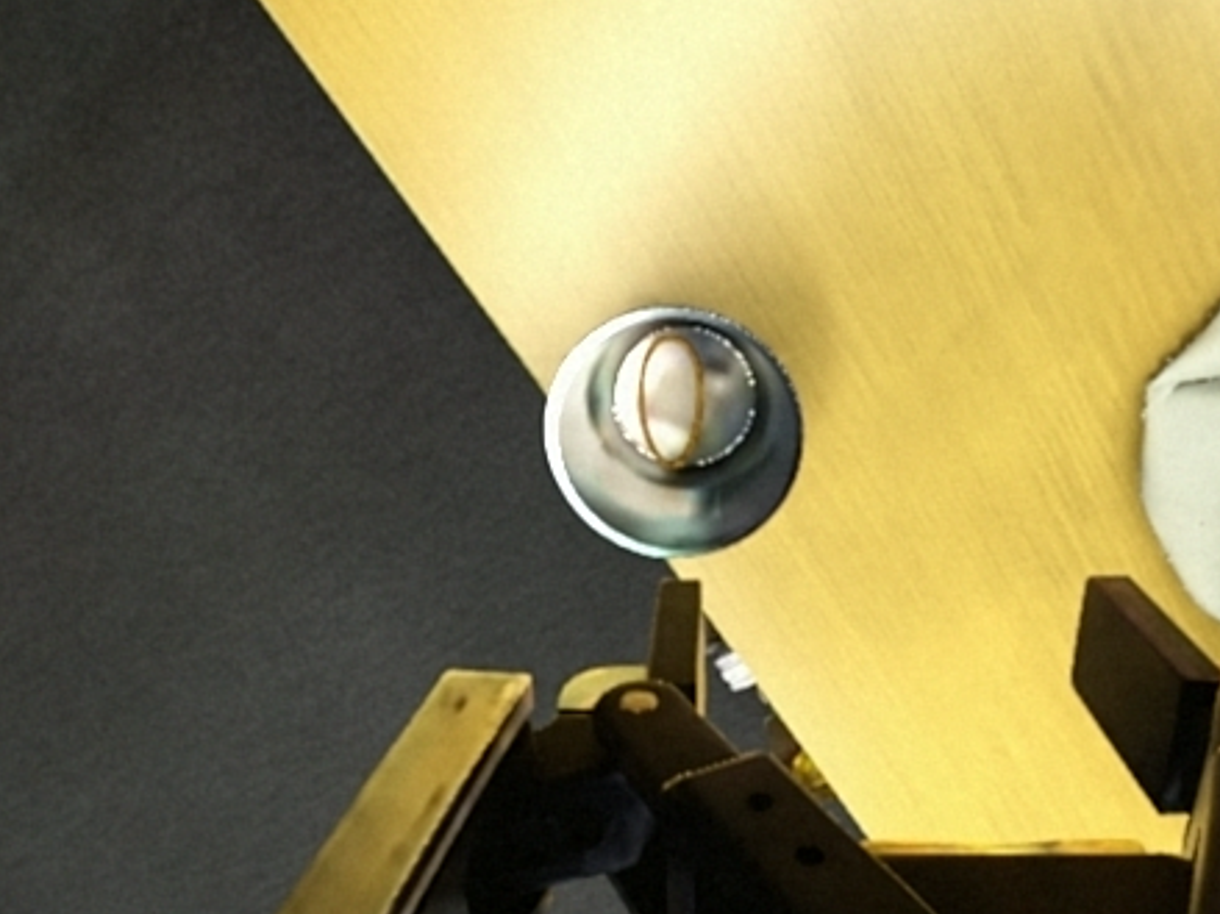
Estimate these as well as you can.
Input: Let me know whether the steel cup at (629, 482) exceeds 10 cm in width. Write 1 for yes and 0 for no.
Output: 0
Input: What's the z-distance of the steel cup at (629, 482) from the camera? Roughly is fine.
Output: Close to 34 cm.
